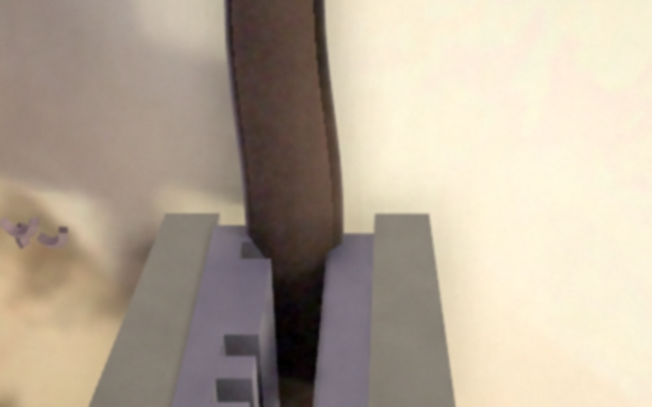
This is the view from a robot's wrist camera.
In camera coordinates, the point at [177, 312] has a depth of 7.8 cm.
In camera coordinates, the point at [227, 362] has a depth of 7.4 cm.
The camera depth at the point at [292, 191] is 8.1 cm.
Along the camera's viewing axis, the point at [351, 375] is 7.3 cm out.
